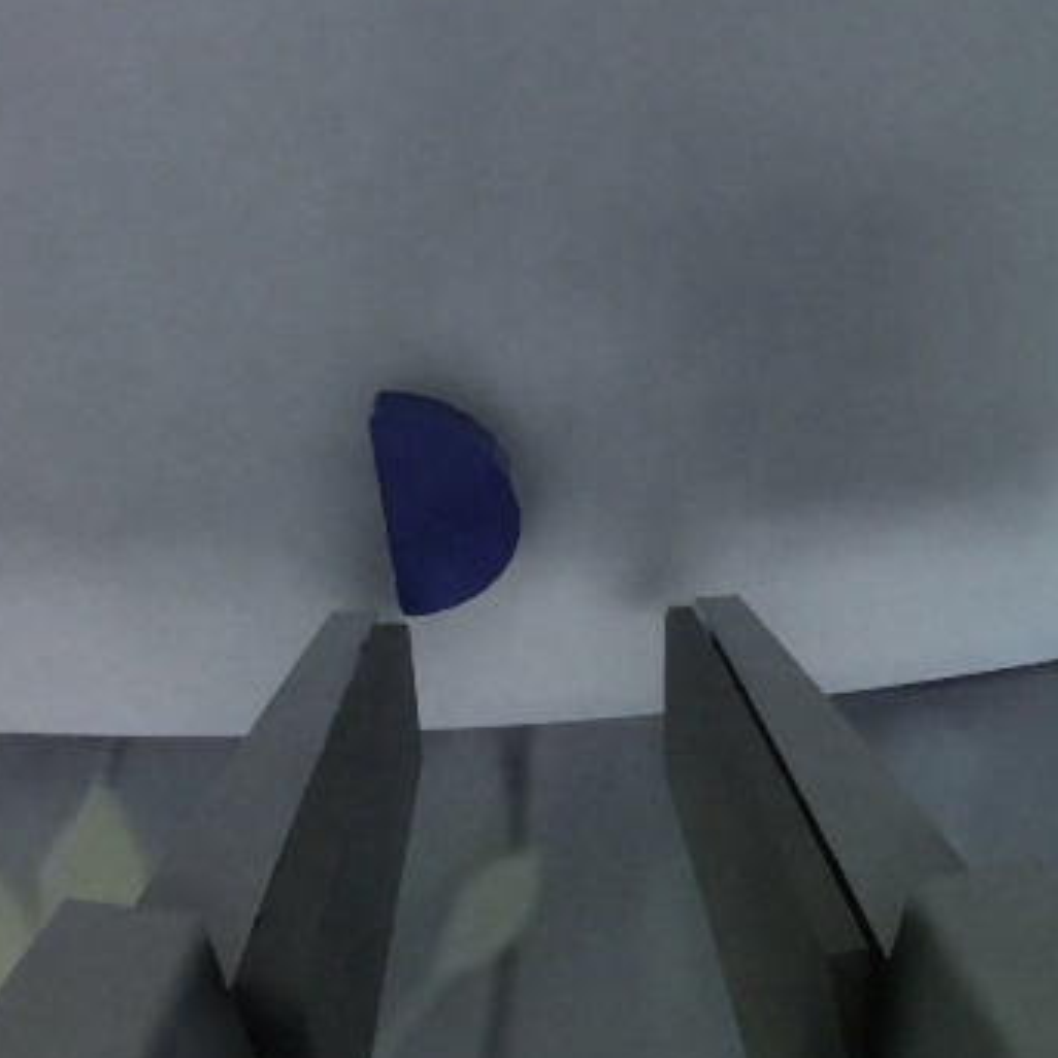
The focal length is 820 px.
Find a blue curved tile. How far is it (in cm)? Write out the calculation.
Position in the image: (447, 552)
Opposite edges: (380, 507), (519, 483)
Apparent span = sqrt((519 - 380)^2 + (507 - 483)^2) = 141 px
Real span: about 1.3 cm
Distance = focal length * real span / apparent span = 820 * 1.3 / 141 = 7.6 cm
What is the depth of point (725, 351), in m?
0.072
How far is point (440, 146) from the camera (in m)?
0.060
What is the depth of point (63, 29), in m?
0.050
